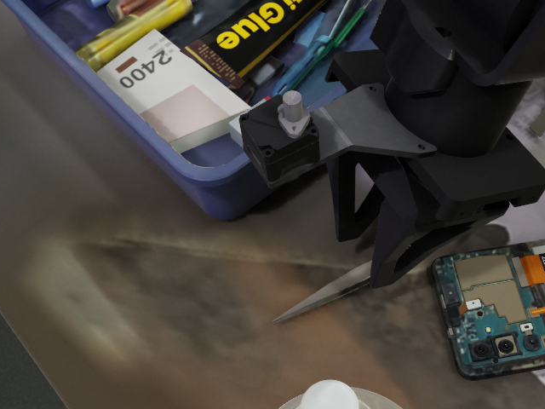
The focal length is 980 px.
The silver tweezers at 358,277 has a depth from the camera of 531 millimetres.
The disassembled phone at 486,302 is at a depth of 516 millimetres.
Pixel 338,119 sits 423 millimetres from the camera.
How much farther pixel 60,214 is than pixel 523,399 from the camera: 93 millimetres.
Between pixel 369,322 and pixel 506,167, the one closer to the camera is pixel 506,167.
